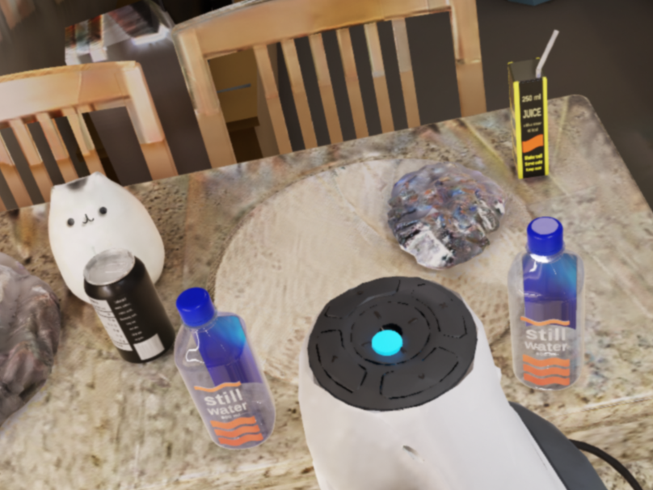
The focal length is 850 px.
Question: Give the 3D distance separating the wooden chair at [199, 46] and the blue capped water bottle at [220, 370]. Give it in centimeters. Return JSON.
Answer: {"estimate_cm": 77.1}

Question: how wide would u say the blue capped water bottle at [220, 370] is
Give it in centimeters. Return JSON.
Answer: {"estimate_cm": 7.0}

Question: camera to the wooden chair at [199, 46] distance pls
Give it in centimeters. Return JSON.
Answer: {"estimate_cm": 133.8}

